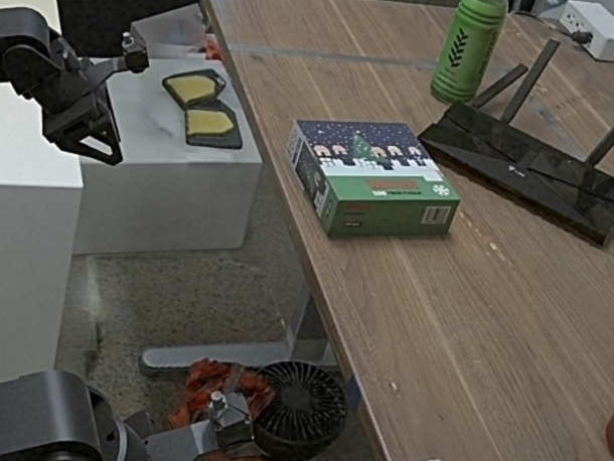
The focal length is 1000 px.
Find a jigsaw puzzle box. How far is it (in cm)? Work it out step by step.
Position in the image: (391, 162)
Edges: (297, 178), (445, 178)
Size in the image = 445 − 297 = 148 px
Physical size ≈ 17.5 cm
Depth = focal length × physical size ÷ size in the image = 1000 × 17.5 ÷ 148 = 118.2 cm
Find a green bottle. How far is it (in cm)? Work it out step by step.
Position in the image: (471, 56)
Edges: (447, 35), (492, 52)
Size in the image = √((492 − 447)² + (52 − 35)²) = 48 px
Physical size ≈ 6.8 cm
Depth = focal length × physical size ÷ size in the image = 1000 × 6.8 ÷ 48 = 141.7 cm
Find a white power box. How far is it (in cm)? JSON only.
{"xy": [610, 40], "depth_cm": 166.8}
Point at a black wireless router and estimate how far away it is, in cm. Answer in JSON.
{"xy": [475, 143], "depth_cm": 131.5}
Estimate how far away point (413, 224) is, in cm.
115.0
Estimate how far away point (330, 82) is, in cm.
144.1
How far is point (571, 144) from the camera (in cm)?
142.5
